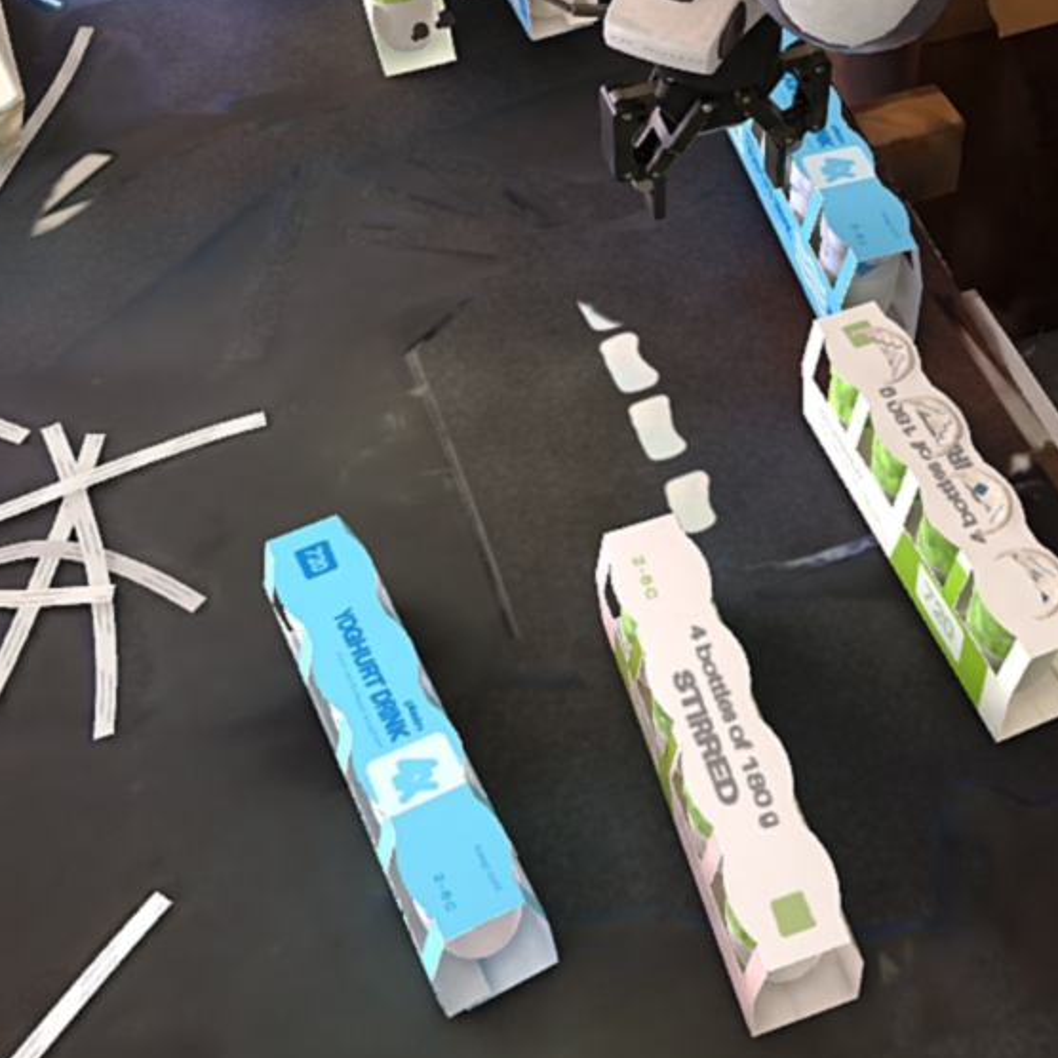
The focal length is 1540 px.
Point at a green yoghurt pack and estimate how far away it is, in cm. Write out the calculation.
Position in the image: (786, 881)
Edge pixels: (638, 523), (814, 1013)
Size in pixels = √((814 − 638)² + (1013 − 523)²) = 521 px
True size ≈ 28.5 cm
Distance from the camera = focal length × true size / size in pixels = 1540 × 28.5 / 521 = 84.2 cm
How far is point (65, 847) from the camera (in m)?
0.90
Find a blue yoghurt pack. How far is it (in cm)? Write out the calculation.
Position in the image: (402, 798)
Edge pixels: (310, 525), (505, 991)
Size in pixels = √((505 − 310)² + (991 − 525)²) = 505 px
True size ≈ 28.5 cm
Distance from the camera = focal length × true size / size in pixels = 1540 × 28.5 / 505 = 86.9 cm
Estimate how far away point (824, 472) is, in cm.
104.4
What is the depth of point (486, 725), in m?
0.94
